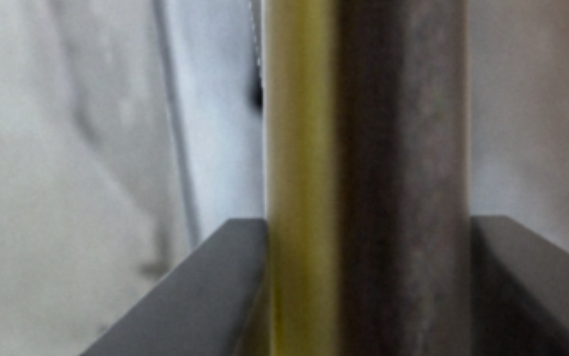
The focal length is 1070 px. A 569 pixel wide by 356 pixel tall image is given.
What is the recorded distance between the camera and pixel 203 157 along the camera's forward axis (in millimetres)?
134

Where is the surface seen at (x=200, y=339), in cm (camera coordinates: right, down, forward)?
(-0.6, 1.2, 7.7)

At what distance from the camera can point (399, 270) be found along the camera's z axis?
0.096 meters

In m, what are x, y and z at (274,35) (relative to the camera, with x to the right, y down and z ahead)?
(-0.001, -0.013, 0.100)

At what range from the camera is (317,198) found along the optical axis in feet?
0.318

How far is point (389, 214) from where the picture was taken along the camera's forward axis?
0.314 ft

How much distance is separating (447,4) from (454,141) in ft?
0.041

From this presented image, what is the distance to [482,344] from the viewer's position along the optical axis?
0.320ft

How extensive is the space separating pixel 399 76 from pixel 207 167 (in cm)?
4.4

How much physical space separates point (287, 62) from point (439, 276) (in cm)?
2.4

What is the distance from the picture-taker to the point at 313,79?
97 mm

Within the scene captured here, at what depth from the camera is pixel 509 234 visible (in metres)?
0.099

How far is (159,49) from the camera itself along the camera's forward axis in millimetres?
133

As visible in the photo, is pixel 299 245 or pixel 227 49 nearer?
pixel 299 245

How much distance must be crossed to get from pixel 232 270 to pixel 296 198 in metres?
0.012

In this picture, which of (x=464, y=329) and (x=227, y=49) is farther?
(x=227, y=49)

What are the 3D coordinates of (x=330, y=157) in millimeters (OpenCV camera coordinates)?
(4, -2, 96)

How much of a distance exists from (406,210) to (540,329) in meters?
0.019

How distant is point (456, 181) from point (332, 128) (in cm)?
1.3

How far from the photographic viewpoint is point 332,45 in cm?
9.6
